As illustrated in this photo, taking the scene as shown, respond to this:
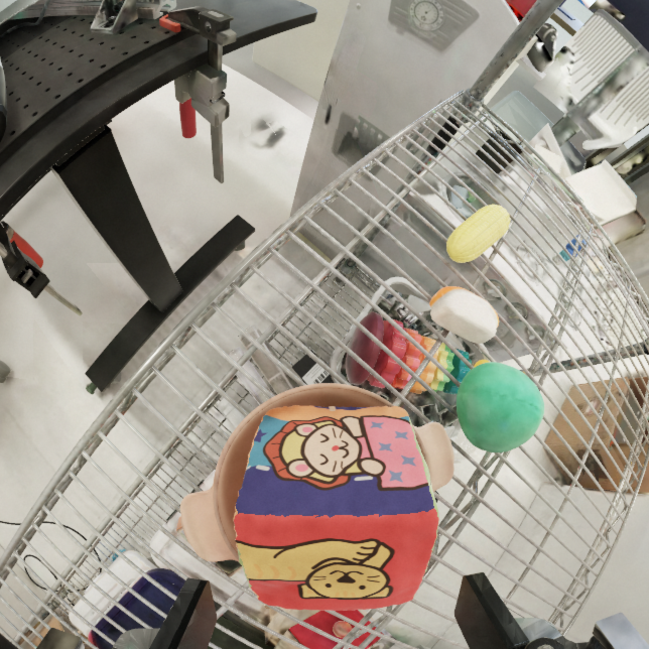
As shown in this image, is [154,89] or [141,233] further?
[141,233]

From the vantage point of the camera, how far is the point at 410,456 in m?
0.137

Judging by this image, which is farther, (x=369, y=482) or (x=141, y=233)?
(x=141, y=233)

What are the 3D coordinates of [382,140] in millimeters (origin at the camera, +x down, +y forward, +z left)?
(-355, 589, -111)

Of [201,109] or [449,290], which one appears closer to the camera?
[449,290]

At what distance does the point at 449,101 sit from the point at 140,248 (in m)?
0.544

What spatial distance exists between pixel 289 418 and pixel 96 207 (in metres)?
0.417

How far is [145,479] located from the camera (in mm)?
187

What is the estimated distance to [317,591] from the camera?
0.121 metres

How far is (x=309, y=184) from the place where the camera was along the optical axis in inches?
33.39

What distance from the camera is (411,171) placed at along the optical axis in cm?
30.2

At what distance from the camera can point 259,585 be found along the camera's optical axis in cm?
12.1

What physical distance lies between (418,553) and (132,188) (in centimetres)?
52.8

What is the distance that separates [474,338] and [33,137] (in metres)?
0.411

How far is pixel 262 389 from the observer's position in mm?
220

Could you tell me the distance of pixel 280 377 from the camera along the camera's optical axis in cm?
74.8

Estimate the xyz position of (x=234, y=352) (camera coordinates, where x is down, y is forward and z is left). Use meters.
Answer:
(0.062, 0.755, 0.204)
